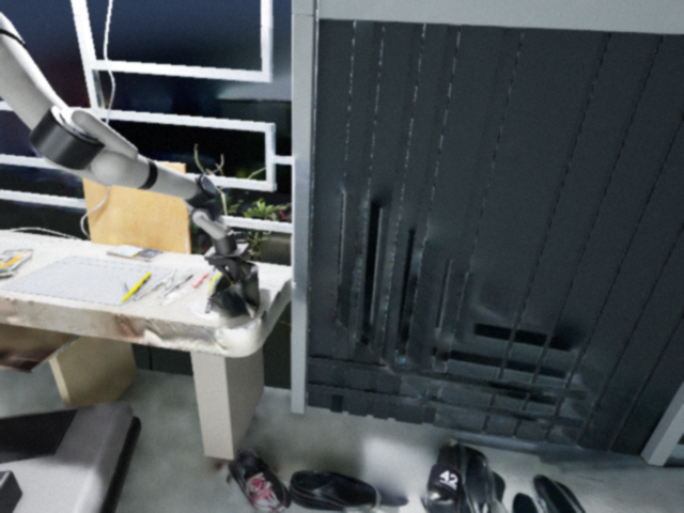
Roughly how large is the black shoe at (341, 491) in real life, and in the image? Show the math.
Real span ≈ 25.9 cm
Endpoints: (290, 478), (376, 501)
Span in pixels = √((376 - 290)² + (501 - 478)²) = 89 px
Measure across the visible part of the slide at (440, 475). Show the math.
Real span ≈ 9.7 cm
Endpoints: (428, 475), (460, 475)
Span in pixels = 460 - 428 = 32 px
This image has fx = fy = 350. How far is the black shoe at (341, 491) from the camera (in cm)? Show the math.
Distance from the camera = focal length × real span / span in pixels = 350 × 25.9 / 89 = 101.9 cm
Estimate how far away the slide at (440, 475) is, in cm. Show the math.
Distance from the camera = focal length × real span / span in pixels = 350 × 9.7 / 32 = 106.1 cm
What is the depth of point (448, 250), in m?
1.03
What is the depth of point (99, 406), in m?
1.06
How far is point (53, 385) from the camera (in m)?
1.38
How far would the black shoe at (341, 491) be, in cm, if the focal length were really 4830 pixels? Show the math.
Distance from the camera = focal length × real span / span in pixels = 4830 × 25.9 / 89 = 1405.6 cm
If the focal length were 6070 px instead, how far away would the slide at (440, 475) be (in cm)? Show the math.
Distance from the camera = focal length × real span / span in pixels = 6070 × 9.7 / 32 = 1840.0 cm
